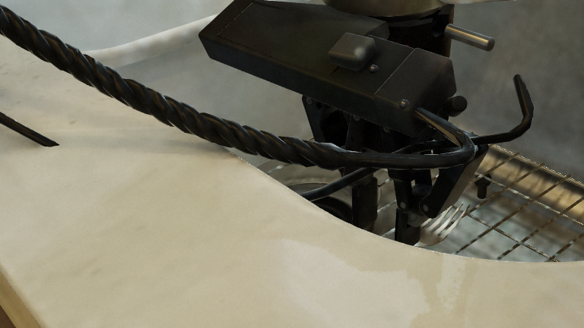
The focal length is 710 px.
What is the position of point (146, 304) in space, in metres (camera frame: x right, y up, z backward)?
(-0.044, -0.043, -0.216)

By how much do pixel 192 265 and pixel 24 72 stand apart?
194 mm

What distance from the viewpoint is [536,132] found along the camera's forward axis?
65.4 centimetres

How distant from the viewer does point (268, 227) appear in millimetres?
245

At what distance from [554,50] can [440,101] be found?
337mm

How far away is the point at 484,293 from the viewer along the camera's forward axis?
21.1 centimetres

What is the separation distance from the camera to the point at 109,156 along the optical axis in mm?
292

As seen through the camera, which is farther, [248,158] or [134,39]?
[134,39]

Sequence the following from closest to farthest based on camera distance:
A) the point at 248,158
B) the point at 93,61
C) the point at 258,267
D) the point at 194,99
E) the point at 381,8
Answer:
the point at 258,267, the point at 93,61, the point at 381,8, the point at 194,99, the point at 248,158

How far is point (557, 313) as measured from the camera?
202mm

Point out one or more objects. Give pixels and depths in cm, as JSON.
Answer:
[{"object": "metal sink grid", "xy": [483, 183], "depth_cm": 63.6}, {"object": "fork", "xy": [426, 234], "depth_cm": 56.8}]

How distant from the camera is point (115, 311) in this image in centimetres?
21.4

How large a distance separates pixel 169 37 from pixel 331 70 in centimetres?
20.4

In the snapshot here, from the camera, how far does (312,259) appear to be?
22.9cm

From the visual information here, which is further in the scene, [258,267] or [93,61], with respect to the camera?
[93,61]

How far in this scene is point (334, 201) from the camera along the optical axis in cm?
68.3

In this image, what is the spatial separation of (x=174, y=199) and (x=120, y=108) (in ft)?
0.275

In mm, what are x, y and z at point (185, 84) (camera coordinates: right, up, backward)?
(-83, 62, -558)
